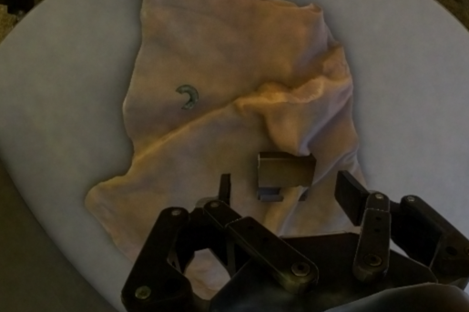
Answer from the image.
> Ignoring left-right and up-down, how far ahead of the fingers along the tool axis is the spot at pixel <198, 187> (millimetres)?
about 34 millimetres
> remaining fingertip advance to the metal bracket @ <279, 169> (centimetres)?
about 1.5 centimetres
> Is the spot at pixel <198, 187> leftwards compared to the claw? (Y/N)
Y
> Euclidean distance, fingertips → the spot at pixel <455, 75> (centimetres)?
about 21.7 centimetres
